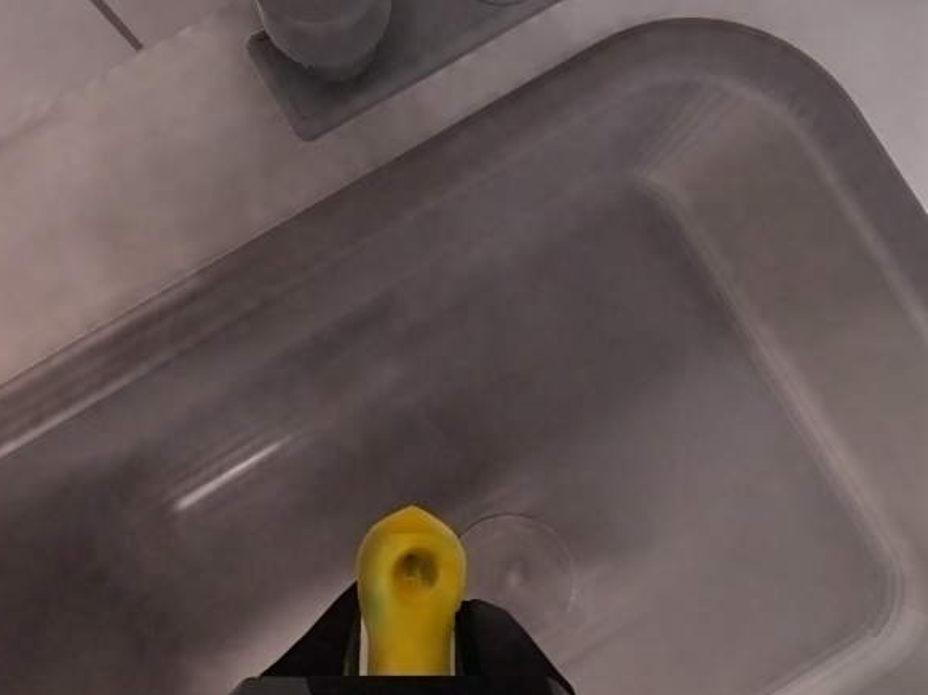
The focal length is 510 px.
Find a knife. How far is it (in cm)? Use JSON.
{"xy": [403, 552], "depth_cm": 9.4}
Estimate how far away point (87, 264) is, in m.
0.11
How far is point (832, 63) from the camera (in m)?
0.11
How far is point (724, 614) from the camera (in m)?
0.14
